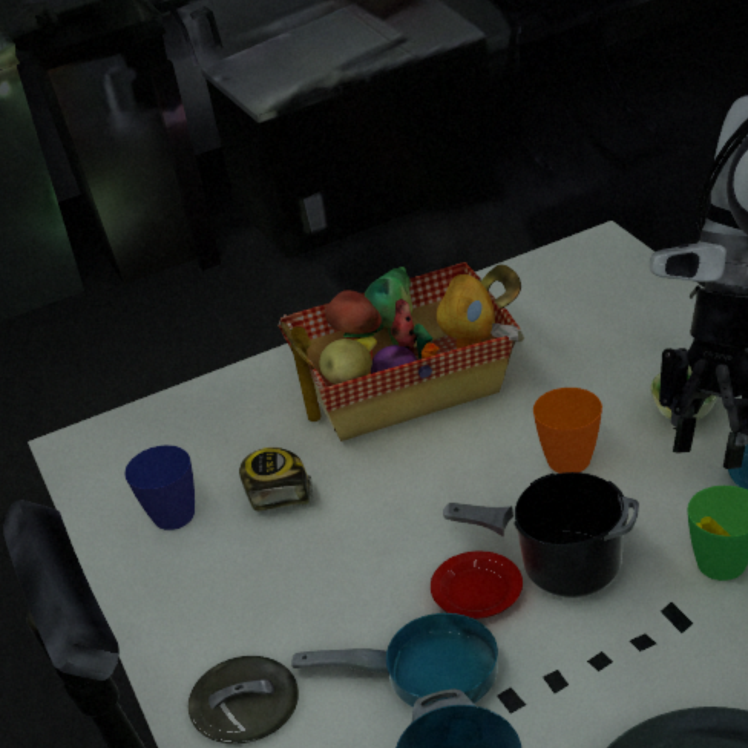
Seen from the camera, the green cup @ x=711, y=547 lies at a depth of 122cm.
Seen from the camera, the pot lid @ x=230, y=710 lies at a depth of 121cm.
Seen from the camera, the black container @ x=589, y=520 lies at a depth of 133cm.
